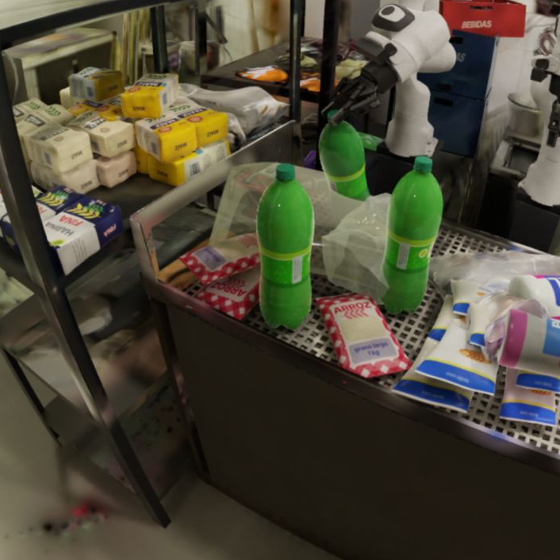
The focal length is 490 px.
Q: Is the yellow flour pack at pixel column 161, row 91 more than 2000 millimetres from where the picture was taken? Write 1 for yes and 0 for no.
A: 0
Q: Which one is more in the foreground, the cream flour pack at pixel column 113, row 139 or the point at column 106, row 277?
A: The cream flour pack at pixel column 113, row 139.
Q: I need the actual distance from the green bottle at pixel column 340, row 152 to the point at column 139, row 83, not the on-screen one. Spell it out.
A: Five hundred twenty-eight millimetres.
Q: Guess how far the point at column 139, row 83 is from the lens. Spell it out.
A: One thousand ninety-eight millimetres.
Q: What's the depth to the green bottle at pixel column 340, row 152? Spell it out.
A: One thousand eighteen millimetres.
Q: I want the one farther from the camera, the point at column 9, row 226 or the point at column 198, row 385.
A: The point at column 198, row 385.
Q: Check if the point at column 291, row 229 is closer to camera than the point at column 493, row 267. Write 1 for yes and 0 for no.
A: 1
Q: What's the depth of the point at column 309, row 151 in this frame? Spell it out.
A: Two thousand two hundred seventy-nine millimetres.
